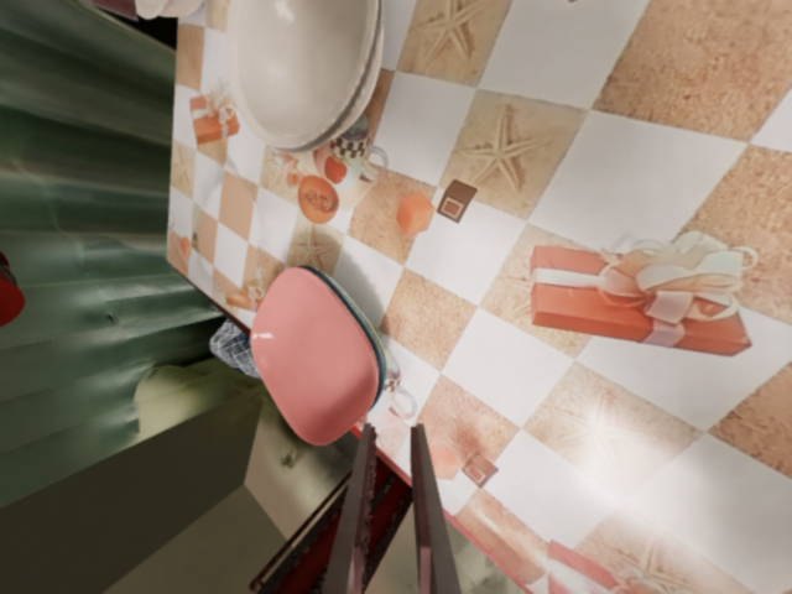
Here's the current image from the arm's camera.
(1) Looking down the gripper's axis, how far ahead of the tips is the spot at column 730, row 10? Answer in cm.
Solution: 1.7 centimeters
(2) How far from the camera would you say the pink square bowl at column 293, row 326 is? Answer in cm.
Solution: 27.5 centimeters
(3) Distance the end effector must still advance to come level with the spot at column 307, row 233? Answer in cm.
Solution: 15.5 centimeters
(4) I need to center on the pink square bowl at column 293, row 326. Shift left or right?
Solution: left
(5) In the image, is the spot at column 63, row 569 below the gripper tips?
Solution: yes
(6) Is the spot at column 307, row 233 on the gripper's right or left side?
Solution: left
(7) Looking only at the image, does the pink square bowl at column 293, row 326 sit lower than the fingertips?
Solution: no
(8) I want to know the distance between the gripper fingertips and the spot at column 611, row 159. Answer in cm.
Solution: 19.0 centimeters
